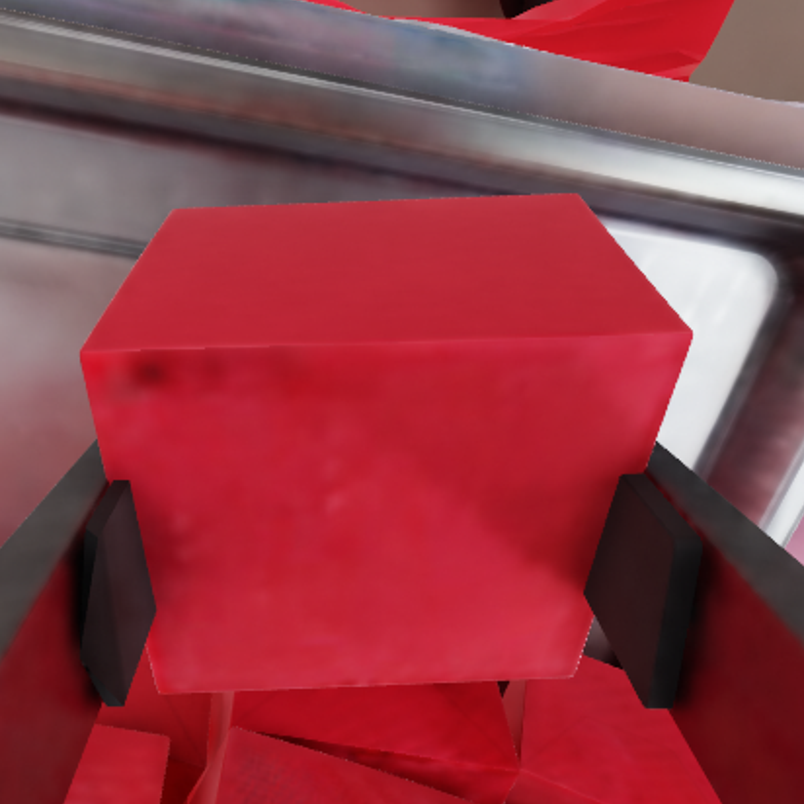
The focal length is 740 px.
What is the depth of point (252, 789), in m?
0.161
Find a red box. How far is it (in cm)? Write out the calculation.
Location: (482, 393)
Edges: (101, 454), (659, 431)
Span in the image = sqrt((659 - 101)^2 + (454 - 431)^2) = 558 px
Real span: about 6.6 cm
Distance = focal length * real span / span in the image = 740 * 6.6 / 558 = 8.8 cm
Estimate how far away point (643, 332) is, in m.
0.080
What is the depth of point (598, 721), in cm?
20.6
